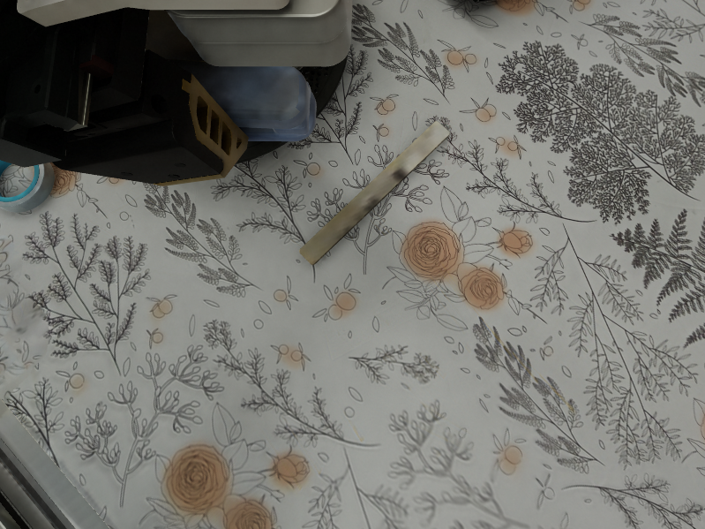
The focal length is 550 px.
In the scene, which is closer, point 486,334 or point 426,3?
point 486,334

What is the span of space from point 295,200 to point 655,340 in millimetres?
249

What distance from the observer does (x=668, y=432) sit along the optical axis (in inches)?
12.89

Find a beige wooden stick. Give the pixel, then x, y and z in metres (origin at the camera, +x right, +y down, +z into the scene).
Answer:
(391, 178), at (0.026, -0.057, 0.368)

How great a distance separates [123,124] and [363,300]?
0.680ft

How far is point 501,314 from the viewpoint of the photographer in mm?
348

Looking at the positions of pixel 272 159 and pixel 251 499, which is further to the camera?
pixel 272 159

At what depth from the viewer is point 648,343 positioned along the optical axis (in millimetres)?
340

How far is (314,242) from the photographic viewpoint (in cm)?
36.1

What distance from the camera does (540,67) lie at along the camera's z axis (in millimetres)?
386

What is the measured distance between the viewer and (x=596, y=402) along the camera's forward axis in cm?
33.3

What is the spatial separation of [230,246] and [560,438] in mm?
241

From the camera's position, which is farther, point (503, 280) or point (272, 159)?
point (272, 159)

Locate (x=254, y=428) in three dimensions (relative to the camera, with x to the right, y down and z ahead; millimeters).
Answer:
(-60, 100, 340)

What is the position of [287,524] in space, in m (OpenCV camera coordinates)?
(-0.038, 0.153, 0.327)

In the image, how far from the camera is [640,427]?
32.9 cm

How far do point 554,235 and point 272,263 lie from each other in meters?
0.19

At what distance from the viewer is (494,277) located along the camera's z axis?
35.4 cm
